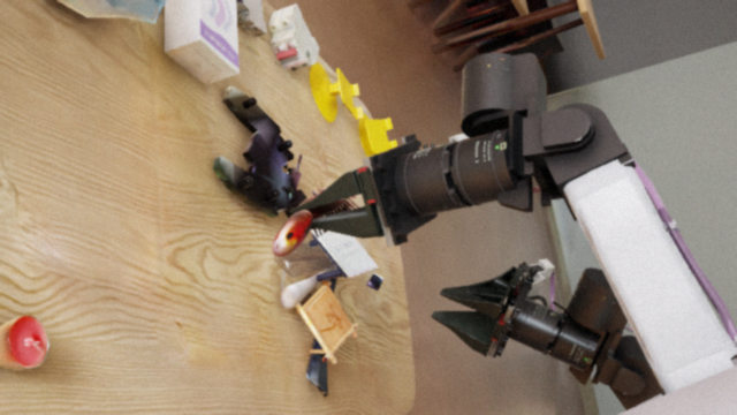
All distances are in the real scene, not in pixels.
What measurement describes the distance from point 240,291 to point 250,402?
116mm

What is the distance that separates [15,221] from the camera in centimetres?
60.1

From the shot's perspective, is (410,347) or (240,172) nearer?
(240,172)

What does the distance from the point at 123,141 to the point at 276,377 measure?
31.4 cm

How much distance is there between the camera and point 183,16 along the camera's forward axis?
854 mm

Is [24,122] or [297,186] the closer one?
[24,122]

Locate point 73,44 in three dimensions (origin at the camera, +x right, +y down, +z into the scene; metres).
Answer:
(-0.255, -0.141, 0.714)

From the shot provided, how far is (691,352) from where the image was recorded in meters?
0.54

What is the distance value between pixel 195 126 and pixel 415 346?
6.309 feet

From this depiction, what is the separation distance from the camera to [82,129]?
69.7 centimetres

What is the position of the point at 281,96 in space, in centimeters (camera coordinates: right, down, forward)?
(-11.6, -14.8, 109.9)

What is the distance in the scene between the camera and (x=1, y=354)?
1.781 ft

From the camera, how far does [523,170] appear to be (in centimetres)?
67.7

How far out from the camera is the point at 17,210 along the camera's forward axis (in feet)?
1.99

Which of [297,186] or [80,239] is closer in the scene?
[80,239]

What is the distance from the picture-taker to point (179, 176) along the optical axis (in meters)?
0.82

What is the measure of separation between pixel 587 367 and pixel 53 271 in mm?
694

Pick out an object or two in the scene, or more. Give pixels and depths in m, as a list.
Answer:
- yellow phone stand [325, 100]: 1.228 m
- long dark bar [313, 366]: 0.980 m
- red candle [30, 352]: 0.556 m
- wide white circuit breaker [296, 34]: 1.106 m
- small bamboo stand [326, 304]: 1.010 m
